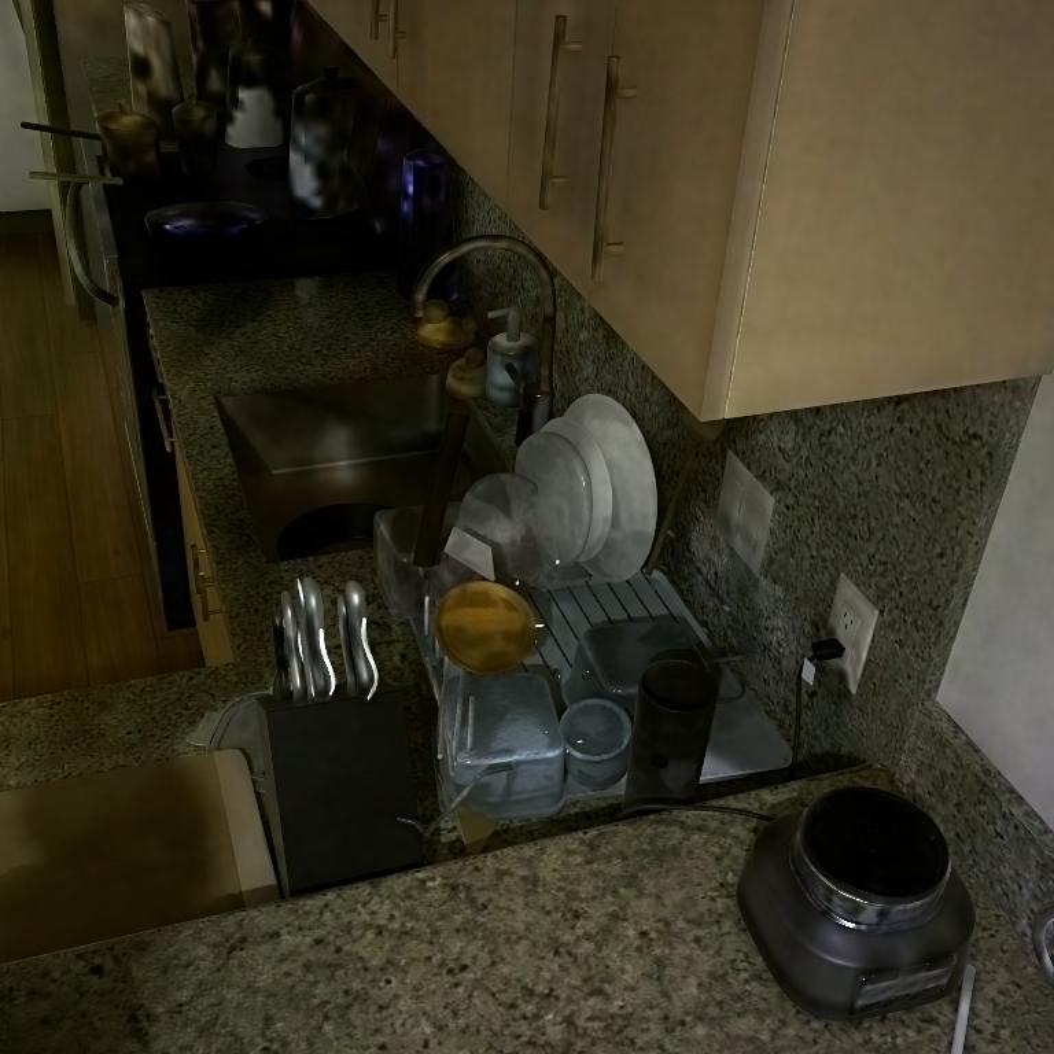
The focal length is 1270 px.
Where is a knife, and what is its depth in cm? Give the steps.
Position in the image: (369, 685)
Edges: (354, 580), (369, 701)
Span in pixels = √((369 - 354)² + (701 - 580)²) = 122 px
Actual span ≈ 11.5 cm
Depth = focal length × actual span / span in pixels = 1270 × 11.5 / 122 = 119.7 cm
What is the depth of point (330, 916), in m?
1.124
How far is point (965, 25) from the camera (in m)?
0.833
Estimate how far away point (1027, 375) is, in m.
1.033
